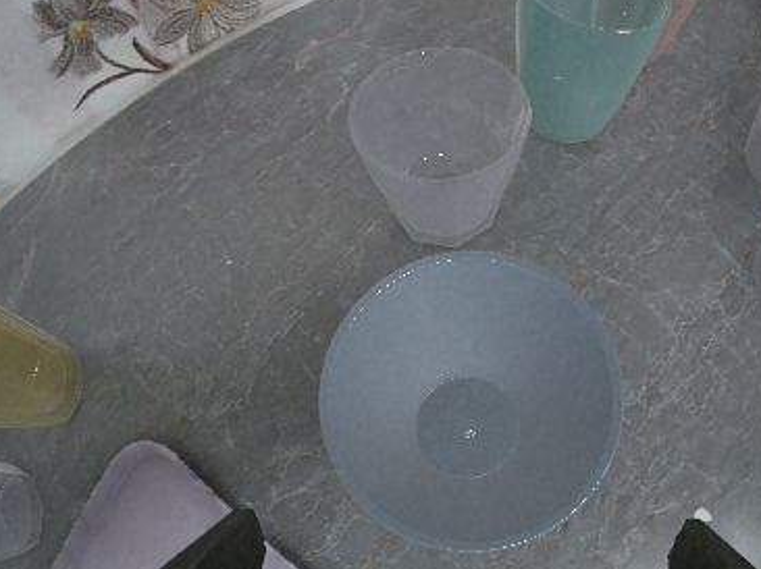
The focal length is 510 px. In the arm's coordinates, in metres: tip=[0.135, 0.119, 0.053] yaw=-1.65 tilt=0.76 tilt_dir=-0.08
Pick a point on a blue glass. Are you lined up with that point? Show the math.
Blue glass: pixel (497, 354)
Where the gripper would land, going straight down: (467, 515)
Offset right in the picture ≈ 0.013 m
Offset up in the picture ≈ 0.065 m
Picture right, in the arm's axes = (cos(yaw), sin(yaw)) = (cos(-1.65), sin(-1.65)) = (-0.079, -0.997)
Picture up, in the arm's axes = (-sin(yaw), cos(yaw)) = (0.997, -0.079)
Move = offset right × picture right + offset up × picture up = 0.013 × (-0.079, -0.997) + 0.065 × (0.997, -0.079) = (0.064, -0.018) m
New position = tip + move = (0.135, 0.119) + (0.064, -0.018) = (0.199, 0.101) m
Length of the move = √(0.064² + (-0.018)²) = 0.066 m
Lined up (within 0.02 m)? 0.066 ≥ 0.02, so no
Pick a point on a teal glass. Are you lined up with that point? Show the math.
Teal glass: pixel (564, 52)
Where the gripper would land, going straight down: (467, 515)
Offset right in the picture ≈ 0.046 m
Offset up in the picture ≈ 0.211 m
Picture right, in the arm's axes = (cos(yaw), sin(yaw)) = (cos(-1.65), sin(-1.65)) = (-0.079, -0.997)
Picture up, in the arm's axes = (-sin(yaw), cos(yaw)) = (0.997, -0.079)
Move = offset right × picture right + offset up × picture up = 0.046 × (-0.079, -0.997) + 0.211 × (0.997, -0.079) = (0.207, -0.063) m
New position = tip + move = (0.135, 0.119) + (0.207, -0.063) = (0.342, 0.056) m
Length of the move = √(0.207² + (-0.063)²) = 0.216 m
Lined up (within 0.02 m)? 0.216 ≥ 0.02, so no
